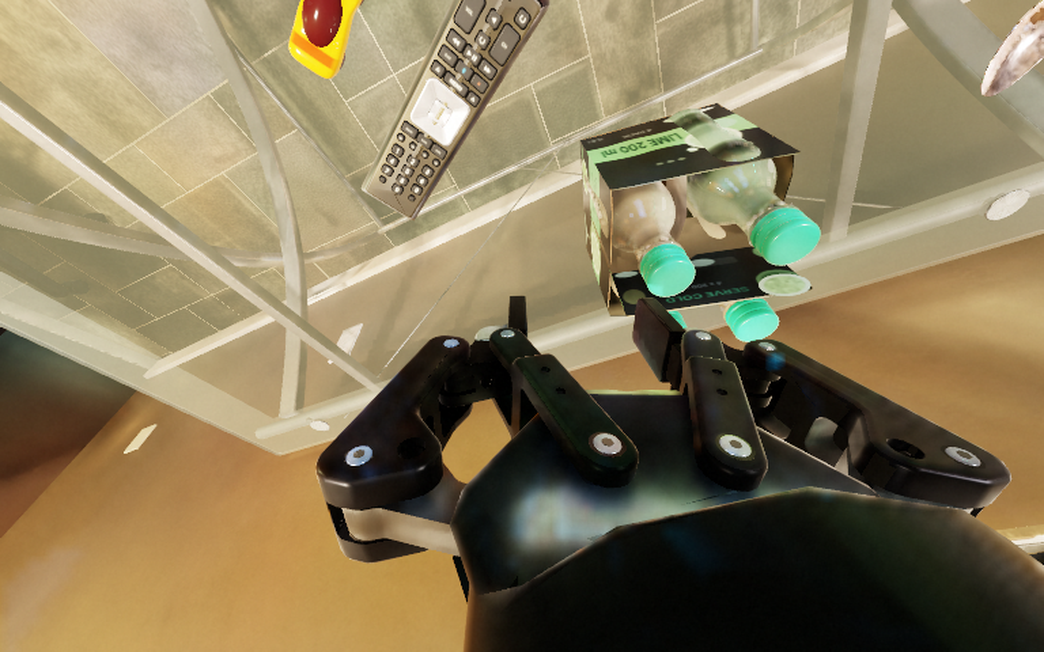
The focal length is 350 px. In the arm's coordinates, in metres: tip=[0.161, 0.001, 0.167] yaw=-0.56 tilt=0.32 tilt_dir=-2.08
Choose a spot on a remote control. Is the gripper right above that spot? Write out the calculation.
Remote control: at (415, 147)
Spot straight below the gripper: (546, 158)
Error right in the image ≈ -0.105 m
Error up in the image ≈ 0.015 m
Image right, in the arm's axes = (cos(yaw), sin(yaw)) = (cos(-0.56), sin(-0.56)) = (0.847, -0.531)
Image up, in the arm's axes = (-sin(yaw), cos(yaw)) = (0.531, 0.847)
Move = error right · image right + error up · image up = -0.105 · (0.847, -0.531) + 0.015 · (0.531, 0.847) = (-0.081, 0.068) m
Goal = tip + move = (0.161, 0.001) + (-0.081, 0.068) = (0.080, 0.069) m
Length of the move = √((-0.081)² + 0.068²) = 0.106 m
Lined up (within 0.02 m)? 0.106 ≥ 0.02, so no
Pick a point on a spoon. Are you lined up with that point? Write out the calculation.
Spoon: at (1016, 48)
Spot straight below the gripper: (546, 158)
Error right in the image ≈ 0.337 m
Error up in the image ≈ 0.086 m
Image right, in the arm's axes = (cos(yaw), sin(yaw)) = (cos(-0.56), sin(-0.56)) = (0.847, -0.531)
Image up, in the arm's axes = (-sin(yaw), cos(yaw)) = (0.531, 0.847)
Move = error right · image right + error up · image up = 0.337 · (0.847, -0.531) + 0.086 · (0.531, 0.847) = (0.331, -0.106) m
Goal = tip + move = (0.161, 0.001) + (0.331, -0.106) = (0.492, -0.105) m
Length of the move = √(0.331² + (-0.106)²) = 0.348 m
Lined up (within 0.02 m)? 0.348 ≥ 0.02, so no
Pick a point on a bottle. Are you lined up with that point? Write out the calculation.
Bottle: at (734, 197)
Spot straight below the gripper: (546, 158)
Error right in the image ≈ 0.100 m
Error up in the image ≈ 0.024 m (as if seen from straight overhead; perspective puts the point's pixel below the landing spot)
Image right, in the arm's axes = (cos(yaw), sin(yaw)) = (cos(-0.56), sin(-0.56)) = (0.847, -0.531)
Image up, in the arm's axes = (-sin(yaw), cos(yaw)) = (0.531, 0.847)
Move = error right · image right + error up · image up = 0.100 · (0.847, -0.531) + 0.024 · (0.531, 0.847) = (0.097, -0.033) m
Goal = tip + move = (0.161, 0.001) + (0.097, -0.033) = (0.258, -0.032) m
Length of the move = √(0.097² + (-0.033)²) = 0.102 m
Lined up (within 0.02 m)? 0.102 ≥ 0.02, so no
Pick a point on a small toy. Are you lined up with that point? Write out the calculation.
Small toy: at (331, 18)
Spot straight below the gripper: (546, 158)
Error right in the image ≈ -0.146 m
Error up in the image ≈ 0.089 m
Image right, in the arm's axes = (cos(yaw), sin(yaw)) = (cos(-0.56), sin(-0.56)) = (0.847, -0.531)
Image up, in the arm's axes = (-sin(yaw), cos(yaw)) = (0.531, 0.847)
Move = error right · image right + error up · image up = -0.146 · (0.847, -0.531) + 0.089 · (0.531, 0.847) = (-0.076, 0.153) m
Goal = tip + move = (0.161, 0.001) + (-0.076, 0.153) = (0.085, 0.154) m
Length of the move = √((-0.076)² + 0.153²) = 0.171 m
Lined up (within 0.02 m)? 0.171 ≥ 0.02, so no
